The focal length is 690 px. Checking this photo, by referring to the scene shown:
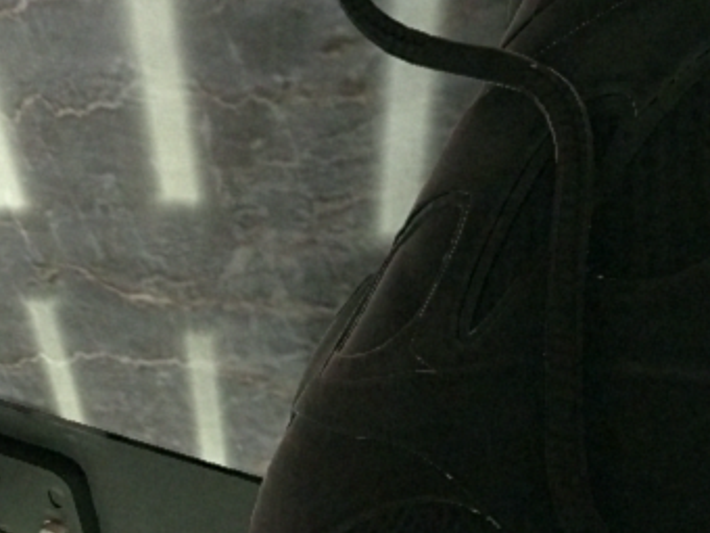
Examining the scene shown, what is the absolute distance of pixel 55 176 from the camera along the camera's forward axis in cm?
20.2

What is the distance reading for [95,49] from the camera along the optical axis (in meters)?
0.180

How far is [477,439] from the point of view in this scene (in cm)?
8.2

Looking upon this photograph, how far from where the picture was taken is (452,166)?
0.100 meters

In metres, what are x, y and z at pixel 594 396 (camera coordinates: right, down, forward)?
(0.025, 0.014, 0.071)

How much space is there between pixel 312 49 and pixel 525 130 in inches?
3.36

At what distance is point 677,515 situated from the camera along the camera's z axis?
0.062 m

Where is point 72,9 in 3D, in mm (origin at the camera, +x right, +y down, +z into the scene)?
(-69, -60, 177)

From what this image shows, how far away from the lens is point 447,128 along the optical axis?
0.159 meters

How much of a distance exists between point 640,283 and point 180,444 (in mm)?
202

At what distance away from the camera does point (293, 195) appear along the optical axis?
0.179m

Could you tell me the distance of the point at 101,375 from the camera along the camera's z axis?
0.237 meters

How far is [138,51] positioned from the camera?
176 mm

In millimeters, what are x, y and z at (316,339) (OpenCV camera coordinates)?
(-11, 22, 198)

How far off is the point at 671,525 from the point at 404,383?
0.040 m
